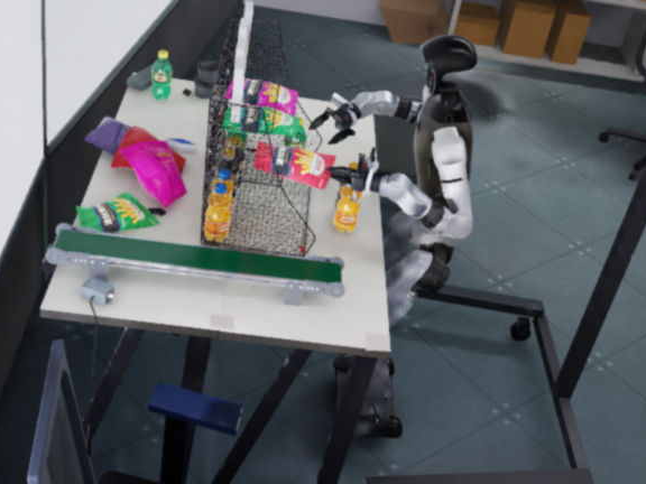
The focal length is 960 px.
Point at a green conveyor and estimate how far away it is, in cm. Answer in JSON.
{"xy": [256, 266], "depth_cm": 227.9}
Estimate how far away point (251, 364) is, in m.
3.213
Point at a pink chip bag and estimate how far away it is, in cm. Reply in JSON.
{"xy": [159, 174], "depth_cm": 251.8}
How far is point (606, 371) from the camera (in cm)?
350.7
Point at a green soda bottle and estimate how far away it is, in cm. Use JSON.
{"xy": [163, 86], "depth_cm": 294.5}
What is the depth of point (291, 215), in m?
2.599
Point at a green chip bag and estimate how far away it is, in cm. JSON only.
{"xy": [108, 219], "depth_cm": 240.2}
